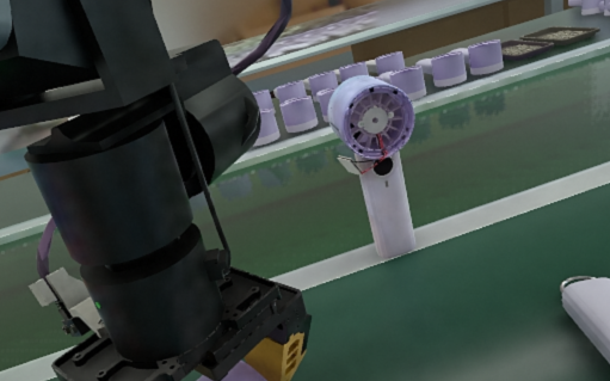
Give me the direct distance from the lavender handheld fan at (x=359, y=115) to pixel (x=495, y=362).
From the lavender handheld fan at (x=359, y=115) to pixel (x=495, y=362) it is 21.8 centimetres.
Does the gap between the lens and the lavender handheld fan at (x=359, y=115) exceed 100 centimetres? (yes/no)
No.
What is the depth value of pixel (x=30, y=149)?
Relative to the camera, pixel (x=30, y=149) sits at a depth of 20.1 centimetres.
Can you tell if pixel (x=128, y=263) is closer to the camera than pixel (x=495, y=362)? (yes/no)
Yes.
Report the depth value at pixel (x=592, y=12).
Along the camera's viewing axis, pixel (x=592, y=12) is 121.0 centimetres out.
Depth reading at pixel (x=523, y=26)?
Along the camera's viewing axis, pixel (x=523, y=26) is 130.7 centimetres out.
